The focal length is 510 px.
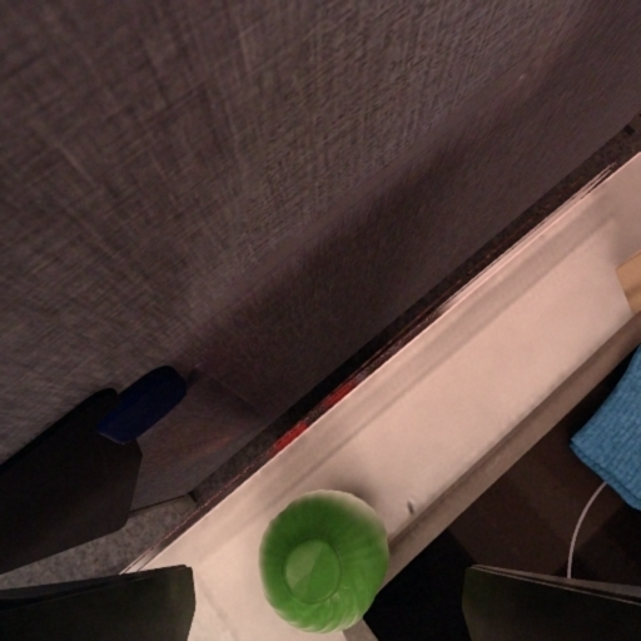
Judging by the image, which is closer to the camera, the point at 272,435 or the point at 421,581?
the point at 421,581

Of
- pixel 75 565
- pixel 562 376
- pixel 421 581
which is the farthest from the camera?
pixel 75 565

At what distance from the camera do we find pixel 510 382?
0.611 feet

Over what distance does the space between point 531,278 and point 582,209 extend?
0.04 metres

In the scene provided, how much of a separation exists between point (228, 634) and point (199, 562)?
0.079 feet

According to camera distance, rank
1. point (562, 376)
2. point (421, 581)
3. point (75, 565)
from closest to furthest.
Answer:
1. point (421, 581)
2. point (562, 376)
3. point (75, 565)

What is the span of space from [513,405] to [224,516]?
0.11 metres

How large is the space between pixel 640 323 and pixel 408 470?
10.1 centimetres

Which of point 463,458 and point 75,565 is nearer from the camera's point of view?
point 463,458

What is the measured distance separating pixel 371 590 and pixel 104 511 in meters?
0.37

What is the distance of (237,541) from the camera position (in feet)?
0.57

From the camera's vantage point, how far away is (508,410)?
184 millimetres

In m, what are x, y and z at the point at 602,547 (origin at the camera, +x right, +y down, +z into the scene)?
(0.093, 0.075, 0.168)

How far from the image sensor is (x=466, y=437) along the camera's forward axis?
0.18 metres

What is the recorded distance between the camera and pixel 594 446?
170mm

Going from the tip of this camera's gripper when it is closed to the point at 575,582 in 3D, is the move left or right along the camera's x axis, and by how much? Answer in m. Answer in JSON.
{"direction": "right", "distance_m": 0.034}

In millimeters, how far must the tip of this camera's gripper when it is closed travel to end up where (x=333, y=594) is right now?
15

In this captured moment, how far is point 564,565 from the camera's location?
0.547 feet

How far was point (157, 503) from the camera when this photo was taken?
25.42 inches

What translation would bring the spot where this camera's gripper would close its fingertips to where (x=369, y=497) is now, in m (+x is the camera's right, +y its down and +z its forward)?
(0.015, 0.004, 0.065)

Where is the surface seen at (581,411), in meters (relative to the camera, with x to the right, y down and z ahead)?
(0.092, 0.032, 0.179)

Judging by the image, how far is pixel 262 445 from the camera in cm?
80.4

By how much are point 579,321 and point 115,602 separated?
179 mm

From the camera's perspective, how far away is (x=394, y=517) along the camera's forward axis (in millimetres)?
175

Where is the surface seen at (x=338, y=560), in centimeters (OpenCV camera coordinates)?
(0.4, 5.9, 12.6)

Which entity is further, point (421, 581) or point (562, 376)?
point (562, 376)

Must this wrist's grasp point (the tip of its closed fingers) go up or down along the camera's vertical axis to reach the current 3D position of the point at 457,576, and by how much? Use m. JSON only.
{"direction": "down", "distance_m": 0.026}
